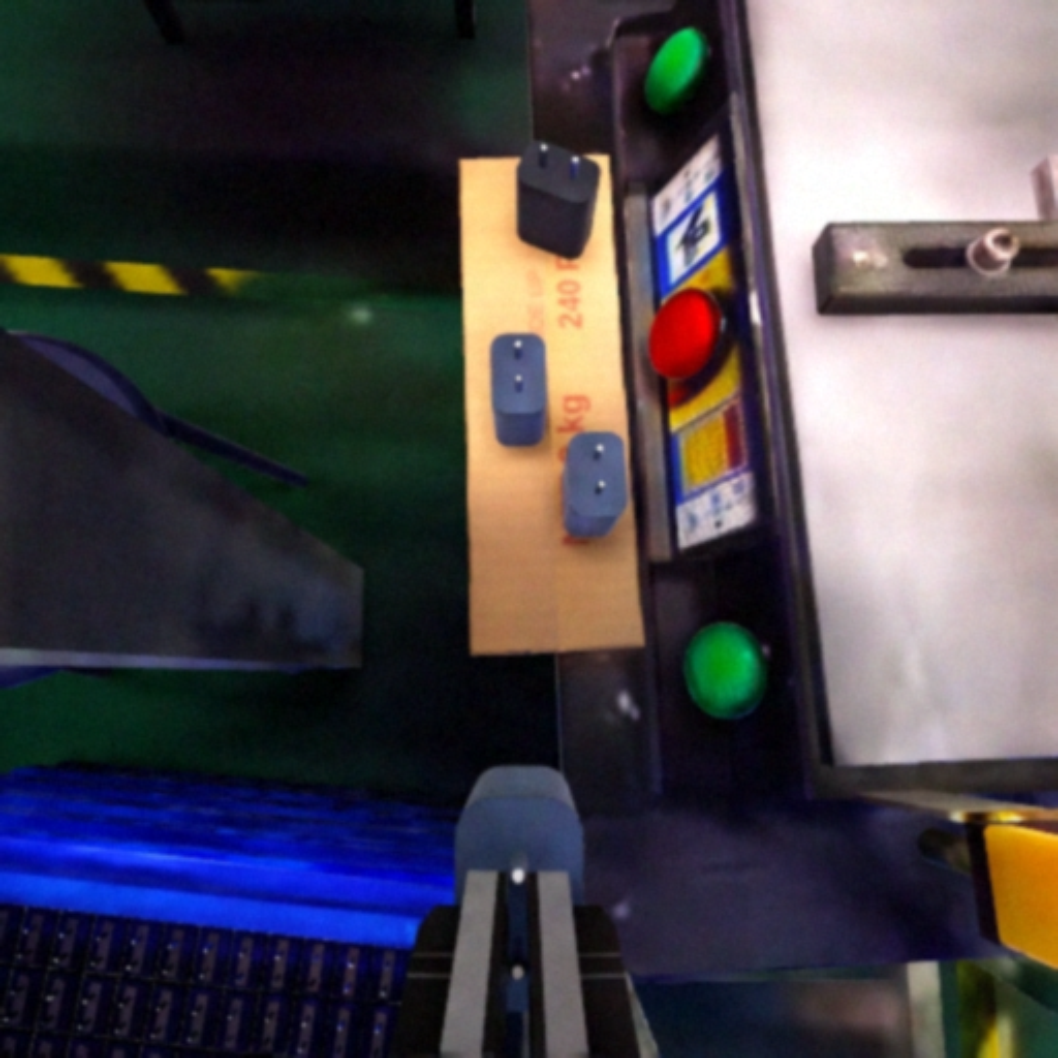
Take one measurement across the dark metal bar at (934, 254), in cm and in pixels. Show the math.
Real size: about 3.4 cm
Edge pixels: (934, 221), (935, 313)
Apparent size = sqrt((935 - 934)^2 + (313 - 221)^2) = 92 px
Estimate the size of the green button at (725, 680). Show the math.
Real size: about 3.8 cm
Edge pixels: (725, 624), (725, 718)
Apparent size = 718 - 624 = 94 px
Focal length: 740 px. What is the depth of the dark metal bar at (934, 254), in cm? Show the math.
Depth = focal length * real size / apparent size = 740 * 3.4 / 92 = 27.3 cm
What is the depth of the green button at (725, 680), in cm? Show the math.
Depth = focal length * real size / apparent size = 740 * 3.8 / 94 = 29.9 cm
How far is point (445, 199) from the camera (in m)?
1.192
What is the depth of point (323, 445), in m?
1.110
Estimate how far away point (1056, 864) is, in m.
0.176
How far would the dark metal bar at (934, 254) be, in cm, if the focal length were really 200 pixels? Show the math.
Depth = focal length * real size / apparent size = 200 * 3.4 / 92 = 7.4 cm
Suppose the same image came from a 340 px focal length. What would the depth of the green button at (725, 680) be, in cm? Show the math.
Depth = focal length * real size / apparent size = 340 * 3.8 / 94 = 13.7 cm
